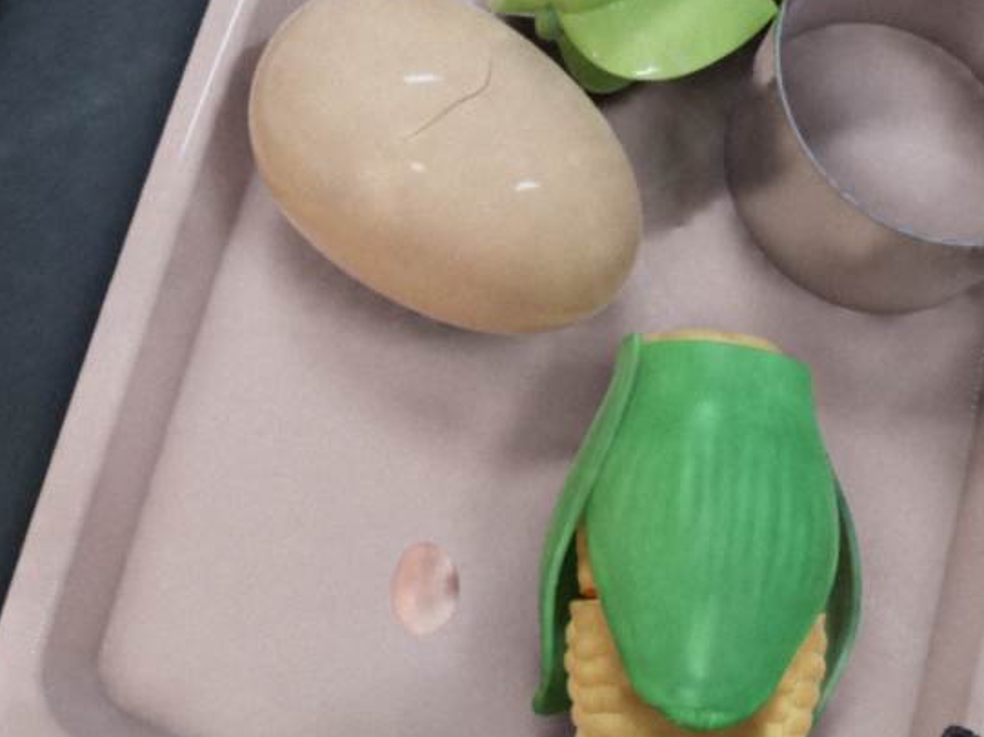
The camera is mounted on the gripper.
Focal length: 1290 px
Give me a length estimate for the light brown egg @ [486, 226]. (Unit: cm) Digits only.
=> 5.8
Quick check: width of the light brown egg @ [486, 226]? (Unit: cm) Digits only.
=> 4.1
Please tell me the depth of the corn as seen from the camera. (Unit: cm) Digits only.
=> 16.4
